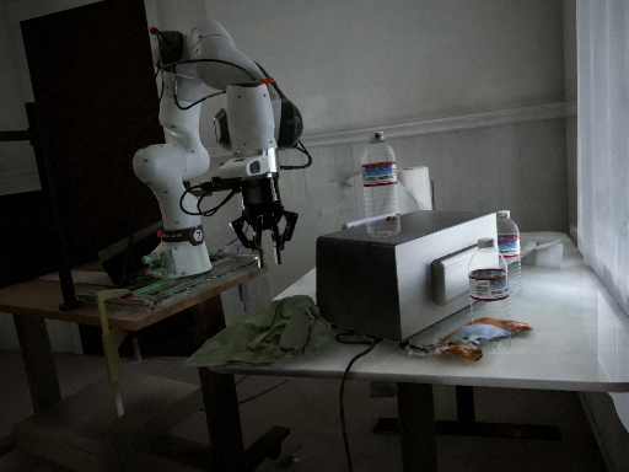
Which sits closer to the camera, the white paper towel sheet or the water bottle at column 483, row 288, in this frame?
The water bottle is in front.

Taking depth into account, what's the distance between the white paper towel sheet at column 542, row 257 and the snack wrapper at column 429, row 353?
Straight line: 628 mm.

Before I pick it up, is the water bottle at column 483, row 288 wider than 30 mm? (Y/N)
Y

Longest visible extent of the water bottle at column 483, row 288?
About 176 mm, I think.

